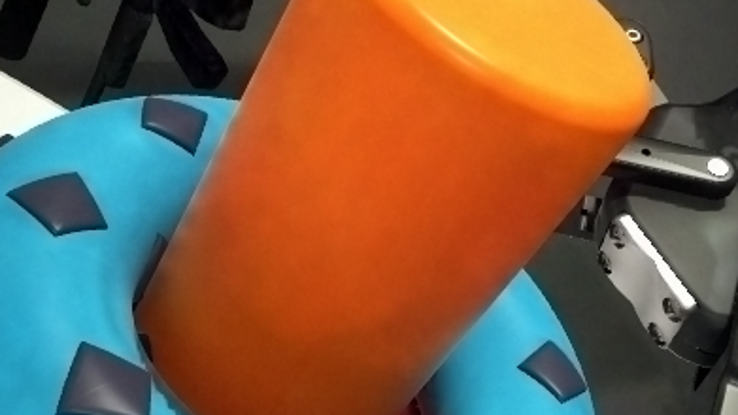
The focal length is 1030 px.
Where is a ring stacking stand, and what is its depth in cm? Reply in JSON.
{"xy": [406, 104], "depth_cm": 9.9}
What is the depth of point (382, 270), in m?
0.110
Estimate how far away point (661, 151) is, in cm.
25.7
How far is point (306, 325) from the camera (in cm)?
11.5
